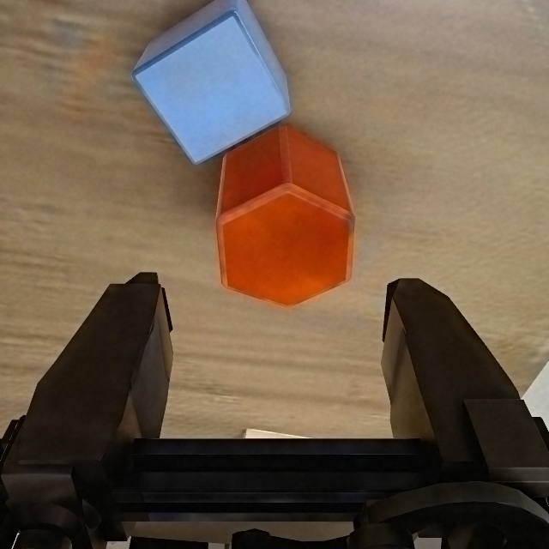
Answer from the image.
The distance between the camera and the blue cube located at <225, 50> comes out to 4.9 in.
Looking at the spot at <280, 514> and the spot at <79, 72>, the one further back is the spot at <79, 72>.
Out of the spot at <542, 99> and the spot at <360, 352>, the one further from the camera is the spot at <360, 352>.
